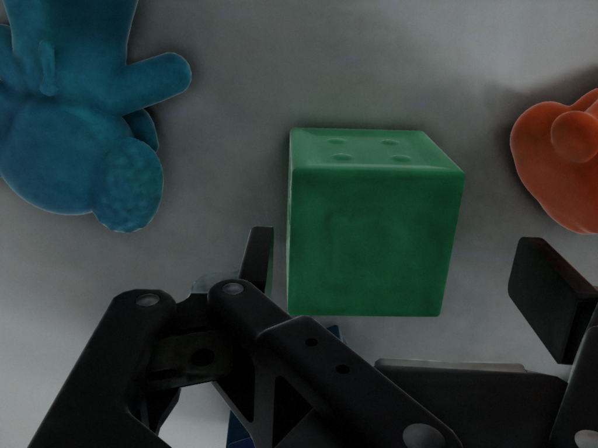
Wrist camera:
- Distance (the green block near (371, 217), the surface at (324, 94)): 0.062 metres
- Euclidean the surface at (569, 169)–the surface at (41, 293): 0.227 metres
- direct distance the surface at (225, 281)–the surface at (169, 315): 0.016 metres
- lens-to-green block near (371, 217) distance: 0.161 metres
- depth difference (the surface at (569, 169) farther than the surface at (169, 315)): 0.068 metres
